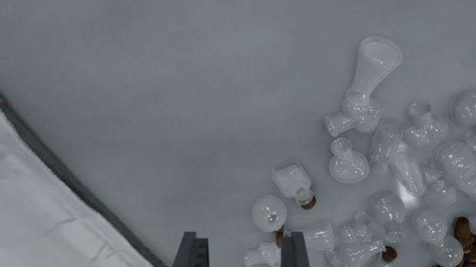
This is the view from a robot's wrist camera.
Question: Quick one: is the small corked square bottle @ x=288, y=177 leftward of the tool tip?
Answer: No

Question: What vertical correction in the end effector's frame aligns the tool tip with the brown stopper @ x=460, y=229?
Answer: 2.5 inches down

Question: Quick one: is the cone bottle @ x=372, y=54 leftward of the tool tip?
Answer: No

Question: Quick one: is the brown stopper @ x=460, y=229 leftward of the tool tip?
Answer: No

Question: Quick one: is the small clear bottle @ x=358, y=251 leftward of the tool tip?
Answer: No

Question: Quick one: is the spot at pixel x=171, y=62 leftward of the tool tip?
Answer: Yes

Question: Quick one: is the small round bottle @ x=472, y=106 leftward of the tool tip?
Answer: No

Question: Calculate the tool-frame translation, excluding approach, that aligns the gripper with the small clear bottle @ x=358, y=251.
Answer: 2.4 inches to the right, then 3.2 inches down

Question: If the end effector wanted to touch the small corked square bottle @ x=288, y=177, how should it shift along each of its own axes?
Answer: 0.7 inches to the right, then 0.7 inches down, then 2.8 inches forward

